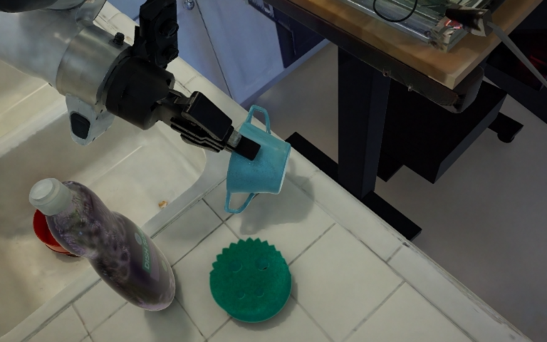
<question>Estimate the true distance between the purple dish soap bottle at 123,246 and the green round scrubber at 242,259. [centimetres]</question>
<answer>Between the purple dish soap bottle at 123,246 and the green round scrubber at 242,259, the distance is 14.4 centimeters.</answer>
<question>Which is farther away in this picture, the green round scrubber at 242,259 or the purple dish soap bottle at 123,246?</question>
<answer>Of the green round scrubber at 242,259 and the purple dish soap bottle at 123,246, the camera is farther from the green round scrubber.</answer>
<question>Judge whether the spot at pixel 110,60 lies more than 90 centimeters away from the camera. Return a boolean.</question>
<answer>False</answer>
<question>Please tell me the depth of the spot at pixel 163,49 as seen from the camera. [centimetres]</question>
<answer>The camera sees the spot at pixel 163,49 at a depth of 50.8 centimeters.</answer>
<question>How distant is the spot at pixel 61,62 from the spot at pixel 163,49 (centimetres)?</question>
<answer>The actual distance between the spot at pixel 163,49 and the spot at pixel 61,62 is close to 12.9 centimeters.</answer>
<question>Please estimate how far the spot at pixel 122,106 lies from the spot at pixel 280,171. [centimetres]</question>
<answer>The estimated distance from the spot at pixel 280,171 to the spot at pixel 122,106 is 19.5 centimeters.</answer>
